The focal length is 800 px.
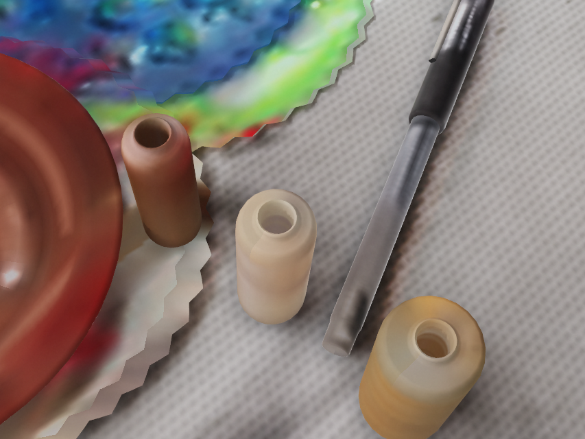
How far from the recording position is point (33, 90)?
261 millimetres

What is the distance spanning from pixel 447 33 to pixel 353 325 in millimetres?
117

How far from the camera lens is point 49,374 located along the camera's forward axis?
0.22m

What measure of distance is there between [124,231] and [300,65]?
90mm

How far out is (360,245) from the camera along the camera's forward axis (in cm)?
25.3

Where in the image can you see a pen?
(341, 337)

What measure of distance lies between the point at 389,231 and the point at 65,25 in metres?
0.14

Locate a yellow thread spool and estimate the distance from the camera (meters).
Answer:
[412, 348], 0.187 meters

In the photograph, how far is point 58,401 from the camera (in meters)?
0.23

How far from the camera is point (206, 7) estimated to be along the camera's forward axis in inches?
11.81

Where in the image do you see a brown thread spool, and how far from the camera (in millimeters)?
(155, 143), 223 millimeters

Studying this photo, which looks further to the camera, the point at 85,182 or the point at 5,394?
the point at 85,182

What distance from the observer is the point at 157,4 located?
0.30 meters

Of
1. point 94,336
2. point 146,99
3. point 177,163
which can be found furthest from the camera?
point 146,99

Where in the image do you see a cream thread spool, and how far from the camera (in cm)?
(280, 243), 19.8 cm

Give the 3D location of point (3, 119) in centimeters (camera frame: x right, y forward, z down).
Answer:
(-9.6, 26.4, -3.4)

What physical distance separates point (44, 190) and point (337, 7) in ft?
0.43

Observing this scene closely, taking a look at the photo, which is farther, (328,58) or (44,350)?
(328,58)

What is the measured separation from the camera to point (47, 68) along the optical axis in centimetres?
28.3

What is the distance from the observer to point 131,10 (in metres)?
0.30

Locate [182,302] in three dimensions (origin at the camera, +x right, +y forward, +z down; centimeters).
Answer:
(-3.4, 24.5, 2.6)
